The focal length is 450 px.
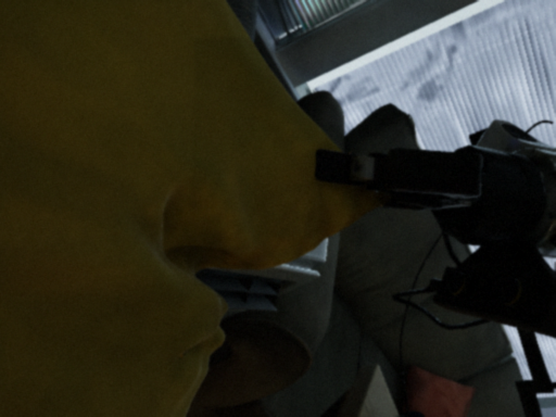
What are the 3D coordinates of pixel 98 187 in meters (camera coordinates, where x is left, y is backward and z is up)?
(0.066, -0.165, 0.008)

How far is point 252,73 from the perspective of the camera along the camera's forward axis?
0.268 m

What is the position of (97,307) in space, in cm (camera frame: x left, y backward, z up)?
(6.8, -16.8, -3.7)

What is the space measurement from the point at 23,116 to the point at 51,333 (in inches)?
2.90

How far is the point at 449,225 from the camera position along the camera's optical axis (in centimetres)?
36.0

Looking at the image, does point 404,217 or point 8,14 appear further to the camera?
point 404,217

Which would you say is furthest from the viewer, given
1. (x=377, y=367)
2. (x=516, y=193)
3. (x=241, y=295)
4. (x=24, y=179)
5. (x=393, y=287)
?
(x=393, y=287)

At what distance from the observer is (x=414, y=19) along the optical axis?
1.442 m

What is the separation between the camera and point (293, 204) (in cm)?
29.8

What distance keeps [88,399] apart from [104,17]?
146 mm

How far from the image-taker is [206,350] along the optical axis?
24.9cm

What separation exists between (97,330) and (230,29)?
0.179 meters

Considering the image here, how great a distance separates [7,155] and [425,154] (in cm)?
23.4

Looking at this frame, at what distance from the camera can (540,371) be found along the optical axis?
816 millimetres

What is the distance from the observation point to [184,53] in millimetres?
214

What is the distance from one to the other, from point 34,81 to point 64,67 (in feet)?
0.043

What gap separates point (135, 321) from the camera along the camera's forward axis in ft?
0.602

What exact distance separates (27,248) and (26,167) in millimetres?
26

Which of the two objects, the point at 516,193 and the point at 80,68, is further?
the point at 516,193

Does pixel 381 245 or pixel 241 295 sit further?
pixel 381 245

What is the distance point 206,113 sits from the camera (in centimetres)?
22.4

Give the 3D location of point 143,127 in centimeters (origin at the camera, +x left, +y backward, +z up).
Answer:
(5.5, -18.4, 3.3)

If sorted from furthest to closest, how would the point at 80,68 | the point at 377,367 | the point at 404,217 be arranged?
1. the point at 404,217
2. the point at 377,367
3. the point at 80,68
